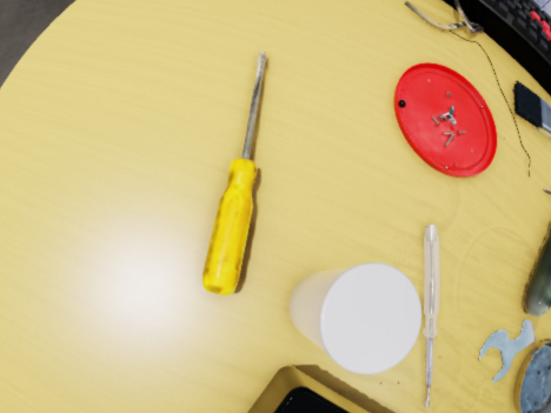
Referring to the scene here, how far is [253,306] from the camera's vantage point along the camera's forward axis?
0.827 ft

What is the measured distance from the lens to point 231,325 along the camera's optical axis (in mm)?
247

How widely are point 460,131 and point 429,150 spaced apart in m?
0.05

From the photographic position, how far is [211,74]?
0.954ft

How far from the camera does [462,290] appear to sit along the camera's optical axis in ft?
0.90

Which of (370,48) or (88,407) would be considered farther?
(370,48)

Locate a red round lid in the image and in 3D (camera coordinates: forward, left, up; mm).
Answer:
(427,80), at (315, -157, 129)

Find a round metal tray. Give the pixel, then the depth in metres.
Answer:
[537, 385], 0.264 metres

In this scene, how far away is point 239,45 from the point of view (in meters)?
0.30

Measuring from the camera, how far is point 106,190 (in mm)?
258

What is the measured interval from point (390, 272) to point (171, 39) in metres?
0.28

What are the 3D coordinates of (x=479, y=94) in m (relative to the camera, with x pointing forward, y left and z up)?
(0.315, -0.219, 0.122)

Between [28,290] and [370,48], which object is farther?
[370,48]

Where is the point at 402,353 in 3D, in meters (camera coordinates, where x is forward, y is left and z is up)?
(0.156, -0.066, -0.071)

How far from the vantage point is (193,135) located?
10.87 inches

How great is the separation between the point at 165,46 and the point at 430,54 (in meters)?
0.27

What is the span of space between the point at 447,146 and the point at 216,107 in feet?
0.71

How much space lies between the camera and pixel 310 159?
28.3 centimetres
